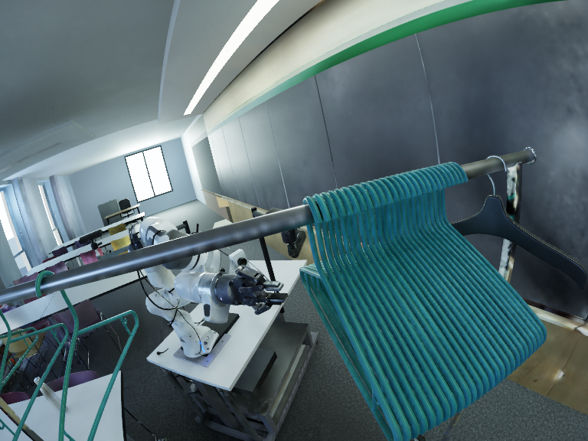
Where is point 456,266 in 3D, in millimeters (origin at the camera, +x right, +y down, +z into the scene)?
(232, 65, 331)

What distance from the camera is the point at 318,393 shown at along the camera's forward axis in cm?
163.5

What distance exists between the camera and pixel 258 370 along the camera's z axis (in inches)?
59.42

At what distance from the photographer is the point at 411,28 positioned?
1153mm

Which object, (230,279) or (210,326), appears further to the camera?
(210,326)

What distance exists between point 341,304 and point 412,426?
28.2 centimetres

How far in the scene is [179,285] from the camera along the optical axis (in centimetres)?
66.6

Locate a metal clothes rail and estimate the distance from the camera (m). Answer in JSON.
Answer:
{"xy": [135, 256], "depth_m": 0.282}

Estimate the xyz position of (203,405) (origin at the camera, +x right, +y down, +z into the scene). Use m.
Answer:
(-0.640, 1.304, 1.505)

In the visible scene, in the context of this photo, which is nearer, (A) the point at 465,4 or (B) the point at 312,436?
(A) the point at 465,4

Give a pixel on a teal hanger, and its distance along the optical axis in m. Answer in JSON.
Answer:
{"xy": [394, 432], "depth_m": 0.186}

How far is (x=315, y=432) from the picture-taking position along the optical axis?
4.348ft

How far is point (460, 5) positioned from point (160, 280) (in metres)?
1.94

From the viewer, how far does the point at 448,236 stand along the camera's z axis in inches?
14.80

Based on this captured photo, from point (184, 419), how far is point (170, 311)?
1.18m

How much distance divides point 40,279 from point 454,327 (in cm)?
55.3

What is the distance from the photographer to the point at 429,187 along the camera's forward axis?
32.0cm

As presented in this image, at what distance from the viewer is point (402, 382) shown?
0.23 metres
